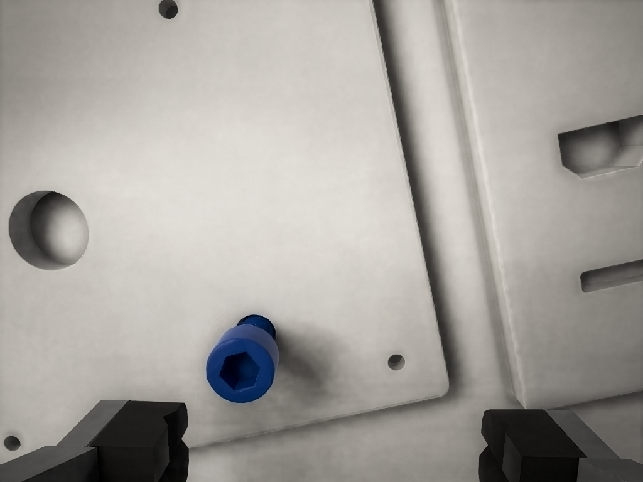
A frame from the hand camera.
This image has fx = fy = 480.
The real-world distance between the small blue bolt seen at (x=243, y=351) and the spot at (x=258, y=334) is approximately 0.005m.
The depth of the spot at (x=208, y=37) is 0.097m.
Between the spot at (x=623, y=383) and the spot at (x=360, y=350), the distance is 0.058m.
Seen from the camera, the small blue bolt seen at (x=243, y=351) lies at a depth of 0.087m.
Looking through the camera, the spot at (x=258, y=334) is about 0.091m away.
